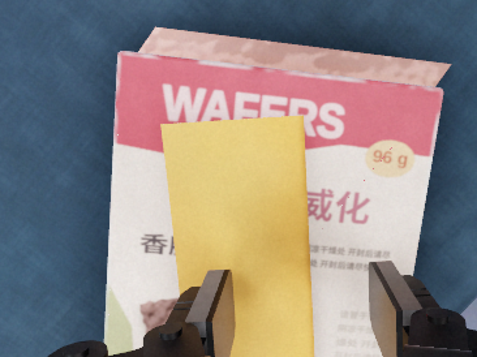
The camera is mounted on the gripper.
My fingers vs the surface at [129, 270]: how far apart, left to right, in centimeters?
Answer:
5.6 cm to the left
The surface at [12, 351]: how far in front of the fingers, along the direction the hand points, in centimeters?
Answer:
4.2 cm
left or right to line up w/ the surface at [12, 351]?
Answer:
left
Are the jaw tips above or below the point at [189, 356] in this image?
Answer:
above
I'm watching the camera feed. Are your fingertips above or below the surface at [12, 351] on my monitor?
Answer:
above
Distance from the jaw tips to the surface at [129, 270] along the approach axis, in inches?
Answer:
0.5 in
